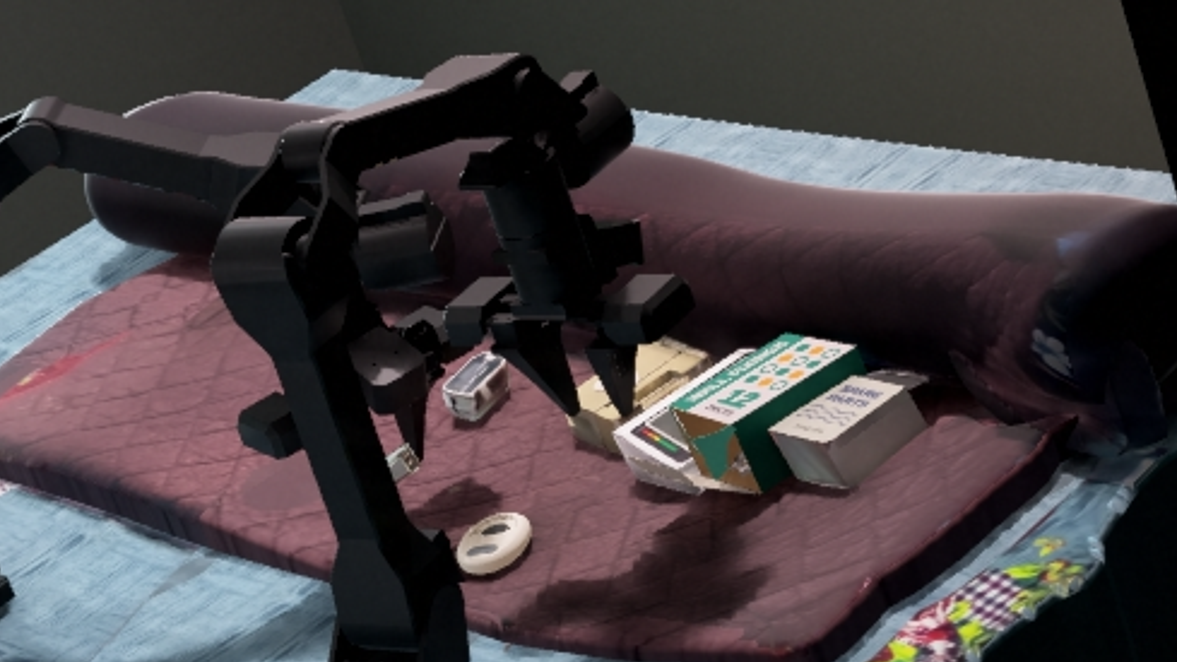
From this photo, how wide is the white carton at (858,429)?

Looks like 0.10 m.

What's the depth to the white carton at (858,429)?

About 3.06 m.

